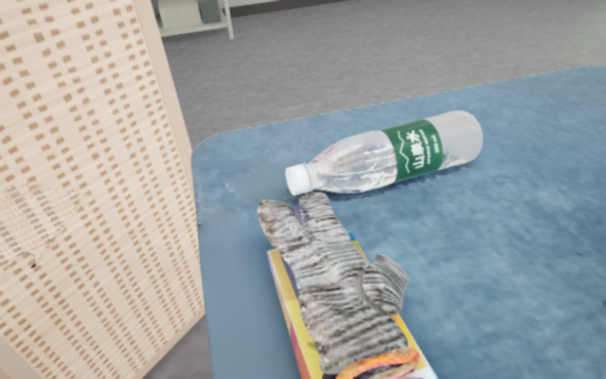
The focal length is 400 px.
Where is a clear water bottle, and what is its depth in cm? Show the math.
Location: (449, 141)
Edge pixels: (308, 177), (480, 130)
Size in the image = √((480 - 308)² + (177 - 130)²) = 178 px
True size ≈ 20.5 cm
Depth = focal length × true size / size in the image = 400 × 20.5 / 178 = 46.1 cm
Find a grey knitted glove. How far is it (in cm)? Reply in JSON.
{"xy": [330, 262], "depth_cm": 30.5}
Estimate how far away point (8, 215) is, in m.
0.624
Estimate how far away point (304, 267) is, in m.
0.306
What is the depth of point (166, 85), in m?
0.777
